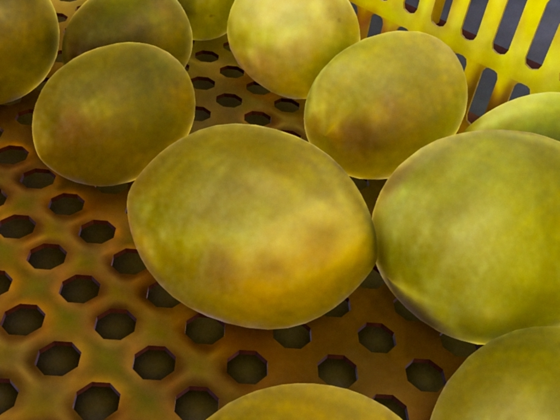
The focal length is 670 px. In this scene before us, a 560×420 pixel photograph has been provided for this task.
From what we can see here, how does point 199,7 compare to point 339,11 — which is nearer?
point 339,11

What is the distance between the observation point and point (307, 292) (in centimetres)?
17.9

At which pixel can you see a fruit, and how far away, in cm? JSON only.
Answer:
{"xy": [294, 205], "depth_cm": 17.2}

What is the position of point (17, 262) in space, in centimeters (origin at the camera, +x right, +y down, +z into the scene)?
(-8.5, 1.7, 21.7)

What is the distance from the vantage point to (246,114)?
0.992 ft

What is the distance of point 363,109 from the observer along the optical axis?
237 mm

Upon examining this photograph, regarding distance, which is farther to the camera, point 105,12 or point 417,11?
point 417,11

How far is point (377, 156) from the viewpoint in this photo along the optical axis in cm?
24.4

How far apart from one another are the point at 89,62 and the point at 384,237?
0.383 ft

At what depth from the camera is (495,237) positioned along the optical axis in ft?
0.568

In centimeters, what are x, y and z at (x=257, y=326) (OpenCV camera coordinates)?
(-0.6, 3.4, 19.3)

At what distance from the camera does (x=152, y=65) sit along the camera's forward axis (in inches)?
9.18

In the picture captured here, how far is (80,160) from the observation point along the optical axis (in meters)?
0.226

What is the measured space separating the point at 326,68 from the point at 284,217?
10.1 cm

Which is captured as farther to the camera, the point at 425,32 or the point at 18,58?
the point at 425,32

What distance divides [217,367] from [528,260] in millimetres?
91

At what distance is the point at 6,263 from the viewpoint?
216 millimetres

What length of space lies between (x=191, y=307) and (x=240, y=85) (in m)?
0.154
